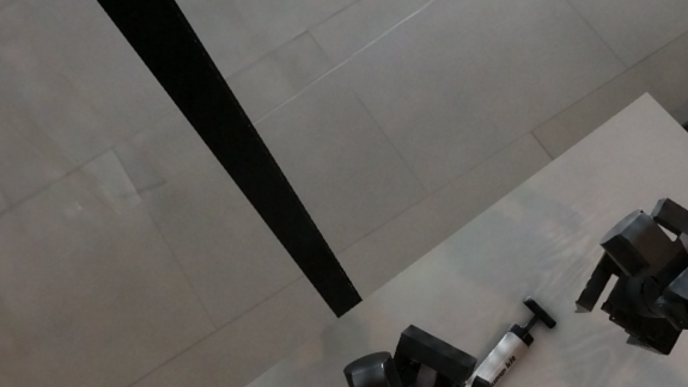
Prompt: Compute the depth of pixel (204,104) in camera coordinates.
Response: 3.1ft

Prompt: What's the depth to pixel (597,363)?
Response: 4.1ft

Prompt: Are the camera and pixel (667,184) separated by more than 10ft? True or false?
Response: false

